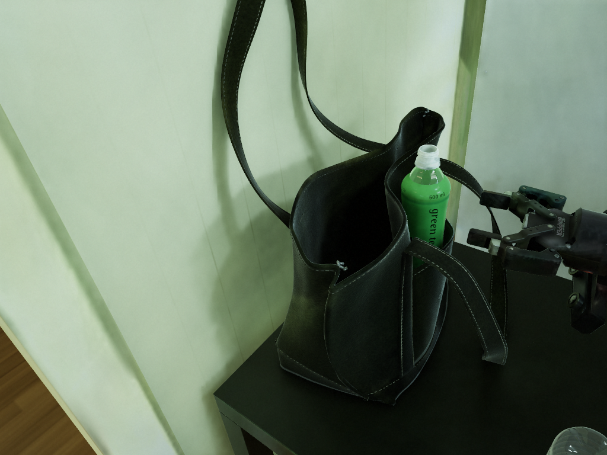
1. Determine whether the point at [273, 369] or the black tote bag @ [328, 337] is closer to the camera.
black tote bag @ [328, 337]
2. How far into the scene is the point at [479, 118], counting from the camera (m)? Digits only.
1.217
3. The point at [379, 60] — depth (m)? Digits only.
0.880
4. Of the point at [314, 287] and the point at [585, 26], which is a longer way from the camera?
point at [585, 26]
